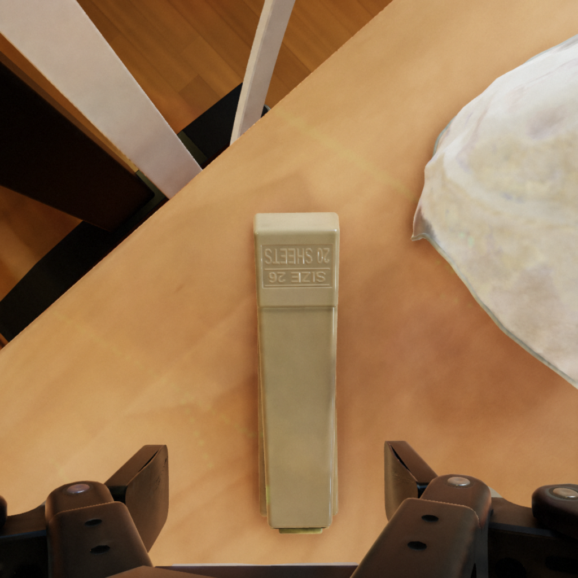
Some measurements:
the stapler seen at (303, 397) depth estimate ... 188mm
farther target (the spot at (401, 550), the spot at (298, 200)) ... The spot at (298, 200)
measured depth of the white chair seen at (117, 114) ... 258mm
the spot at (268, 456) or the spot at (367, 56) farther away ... The spot at (367, 56)
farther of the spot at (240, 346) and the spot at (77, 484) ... The spot at (240, 346)
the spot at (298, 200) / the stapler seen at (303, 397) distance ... 99mm
